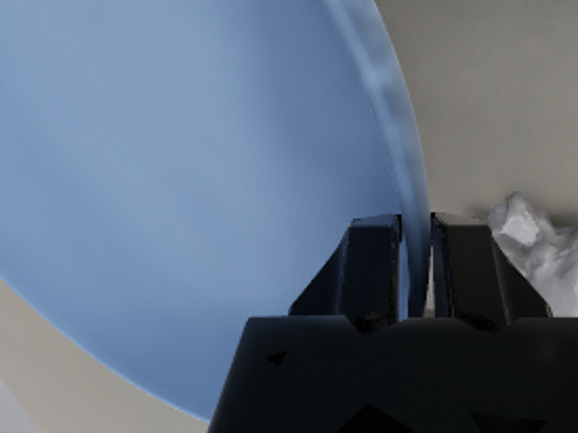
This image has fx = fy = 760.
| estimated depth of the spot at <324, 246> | 185 millimetres |
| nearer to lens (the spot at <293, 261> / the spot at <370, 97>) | the spot at <370, 97> |
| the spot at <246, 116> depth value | 174 millimetres |
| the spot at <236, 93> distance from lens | 171 millimetres |
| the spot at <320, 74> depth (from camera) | 151 millimetres |
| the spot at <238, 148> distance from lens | 183 millimetres |
